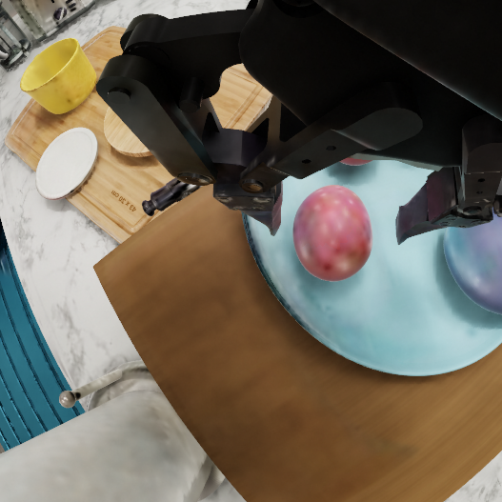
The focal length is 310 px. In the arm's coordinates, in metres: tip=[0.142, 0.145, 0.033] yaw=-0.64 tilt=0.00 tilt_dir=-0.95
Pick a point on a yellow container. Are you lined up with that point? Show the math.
Yellow container: pixel (67, 89)
Going straight down, the gripper lands at: (327, 238)
Gap right in the picture ≈ -0.348 m
Gap up in the picture ≈ 0.251 m
Picture right, in the arm's axes = (cos(yaw), sin(yaw)) = (cos(-0.64), sin(-0.64)) = (0.802, -0.597)
Picture up, in the arm's axes = (-sin(yaw), cos(yaw)) = (0.597, 0.802)
Move = gap right * picture right + gap up * picture up = -0.348 * (0.802, -0.597) + 0.251 * (0.597, 0.802) = (-0.129, 0.409) m
Target = tip + move = (0.142, 0.145) + (-0.129, 0.409) = (0.013, 0.554) m
Distance to move = sqrt((-0.129)^2 + 0.409^2) = 0.429 m
Lined up (within 0.02 m)? 0.429 >= 0.02, so no
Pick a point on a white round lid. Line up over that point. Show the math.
White round lid: pixel (56, 176)
Going straight down, the gripper lands at: (327, 238)
Gap right in the picture ≈ -0.345 m
Gap up in the picture ≈ 0.121 m
Picture right, in the arm's axes = (cos(yaw), sin(yaw)) = (cos(-0.64), sin(-0.64)) = (0.802, -0.597)
Picture up, in the arm's axes = (-sin(yaw), cos(yaw)) = (0.597, 0.802)
Move = gap right * picture right + gap up * picture up = -0.345 * (0.802, -0.597) + 0.121 * (0.597, 0.802) = (-0.204, 0.303) m
Target = tip + move = (0.142, 0.145) + (-0.204, 0.303) = (-0.062, 0.448) m
Distance to move = sqrt((-0.204)^2 + 0.303^2) = 0.365 m
Lined up before the move (within 0.02 m)? 0.365 >= 0.02, so no
